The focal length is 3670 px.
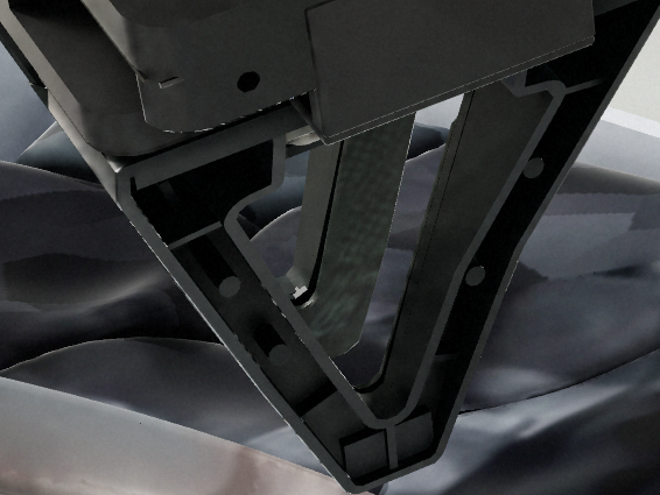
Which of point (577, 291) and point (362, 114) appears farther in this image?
point (577, 291)

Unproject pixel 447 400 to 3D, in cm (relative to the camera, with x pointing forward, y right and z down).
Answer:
(44.7, 1.4, 1.9)

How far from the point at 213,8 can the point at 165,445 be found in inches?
6.55

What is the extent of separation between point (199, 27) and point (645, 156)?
1.525 ft

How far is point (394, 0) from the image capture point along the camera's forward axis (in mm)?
363

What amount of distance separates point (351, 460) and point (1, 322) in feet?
1.040

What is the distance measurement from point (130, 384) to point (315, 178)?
0.287 meters

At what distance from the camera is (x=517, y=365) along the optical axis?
0.751m

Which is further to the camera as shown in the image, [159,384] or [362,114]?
[159,384]

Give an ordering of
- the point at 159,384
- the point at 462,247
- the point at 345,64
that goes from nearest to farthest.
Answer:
the point at 345,64, the point at 462,247, the point at 159,384

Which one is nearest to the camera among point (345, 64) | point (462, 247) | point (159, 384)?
point (345, 64)

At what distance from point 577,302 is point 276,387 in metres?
0.334

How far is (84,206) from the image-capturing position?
80.1 centimetres

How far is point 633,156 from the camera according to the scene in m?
0.814

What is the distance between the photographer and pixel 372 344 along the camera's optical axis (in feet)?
2.477

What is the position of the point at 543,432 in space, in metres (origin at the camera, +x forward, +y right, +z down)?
(0.729, 0.043, 0.037)

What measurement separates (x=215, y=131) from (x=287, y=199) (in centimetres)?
43.1

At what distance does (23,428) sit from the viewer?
0.522 m

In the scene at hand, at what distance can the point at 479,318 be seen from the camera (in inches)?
17.27

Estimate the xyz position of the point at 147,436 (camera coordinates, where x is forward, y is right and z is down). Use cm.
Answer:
(51.4, -2.6, 2.6)

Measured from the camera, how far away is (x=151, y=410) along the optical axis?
73.5cm

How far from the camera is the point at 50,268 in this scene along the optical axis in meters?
0.783
